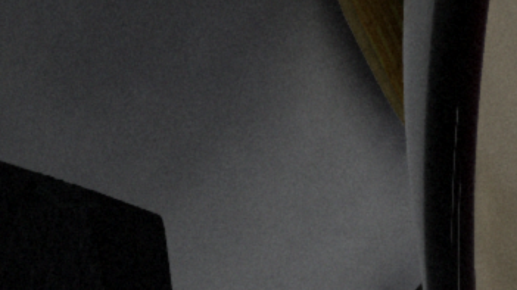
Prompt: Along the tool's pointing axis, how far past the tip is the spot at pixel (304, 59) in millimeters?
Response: 233

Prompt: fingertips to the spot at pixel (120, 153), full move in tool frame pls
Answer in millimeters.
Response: 78 left, 109 down, 169 forward

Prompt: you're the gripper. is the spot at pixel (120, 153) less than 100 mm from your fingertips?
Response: no

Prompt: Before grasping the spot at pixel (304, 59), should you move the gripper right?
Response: no

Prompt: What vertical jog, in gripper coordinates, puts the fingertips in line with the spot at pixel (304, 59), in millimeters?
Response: 111 down

